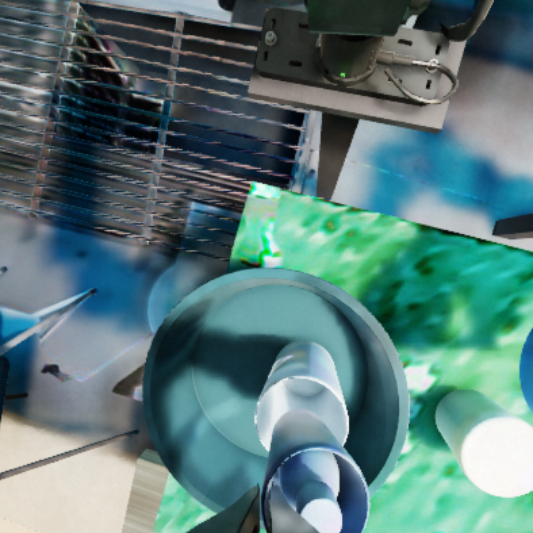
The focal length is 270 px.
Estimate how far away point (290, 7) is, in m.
0.87
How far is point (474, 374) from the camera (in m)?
0.31
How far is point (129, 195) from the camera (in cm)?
97.4
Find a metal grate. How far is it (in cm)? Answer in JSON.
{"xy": [176, 34], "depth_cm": 90.3}
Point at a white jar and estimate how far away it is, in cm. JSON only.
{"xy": [524, 459], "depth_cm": 24.5}
